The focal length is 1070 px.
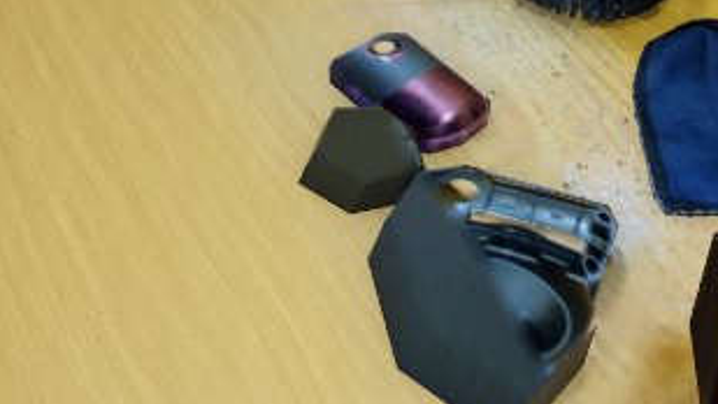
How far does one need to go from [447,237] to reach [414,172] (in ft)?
0.116

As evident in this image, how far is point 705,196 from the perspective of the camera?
0.388 metres

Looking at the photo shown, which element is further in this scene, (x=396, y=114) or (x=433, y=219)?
(x=396, y=114)

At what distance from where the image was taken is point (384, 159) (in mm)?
383

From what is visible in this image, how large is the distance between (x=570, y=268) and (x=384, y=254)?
2.35 inches

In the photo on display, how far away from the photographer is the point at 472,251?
0.352 meters

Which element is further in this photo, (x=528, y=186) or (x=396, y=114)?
(x=396, y=114)

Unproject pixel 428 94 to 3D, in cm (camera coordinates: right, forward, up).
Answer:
(2.6, 41.3, 4.1)

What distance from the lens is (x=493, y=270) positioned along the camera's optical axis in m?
0.347

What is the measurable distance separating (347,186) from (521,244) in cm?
6.7

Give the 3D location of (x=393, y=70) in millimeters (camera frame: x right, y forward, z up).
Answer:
(13, 422, 51)

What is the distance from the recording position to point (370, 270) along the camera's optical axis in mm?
369

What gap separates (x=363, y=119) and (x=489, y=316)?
0.316 feet

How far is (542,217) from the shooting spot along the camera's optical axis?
36.2cm

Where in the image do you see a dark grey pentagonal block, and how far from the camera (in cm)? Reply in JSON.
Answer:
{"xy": [354, 154], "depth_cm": 38.5}

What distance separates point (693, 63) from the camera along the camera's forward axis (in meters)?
0.430

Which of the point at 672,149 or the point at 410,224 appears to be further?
the point at 672,149

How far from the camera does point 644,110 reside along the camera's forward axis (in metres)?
0.416
